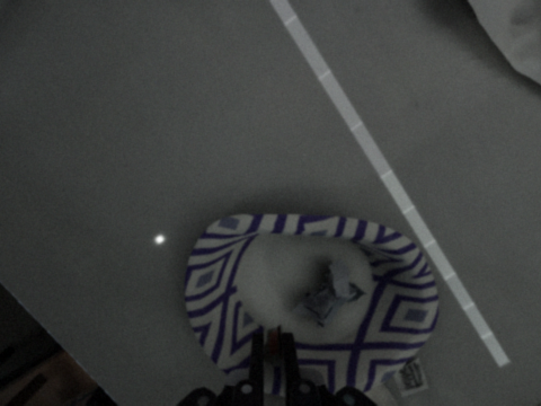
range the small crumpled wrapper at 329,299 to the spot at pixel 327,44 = 17.3 cm
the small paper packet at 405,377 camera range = 20.3 cm
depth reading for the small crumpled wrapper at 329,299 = 17.2 cm
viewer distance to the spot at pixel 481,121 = 17.5 cm
